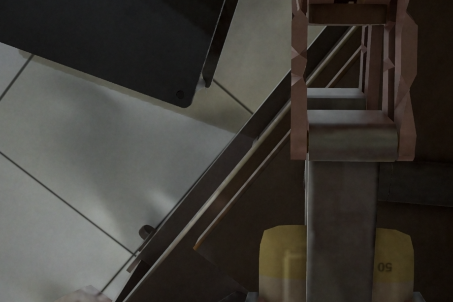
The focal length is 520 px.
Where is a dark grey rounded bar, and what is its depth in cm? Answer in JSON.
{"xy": [451, 190], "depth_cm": 42.8}
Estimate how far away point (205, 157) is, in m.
1.156
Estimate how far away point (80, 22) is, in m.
0.776
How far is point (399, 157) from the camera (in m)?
0.132
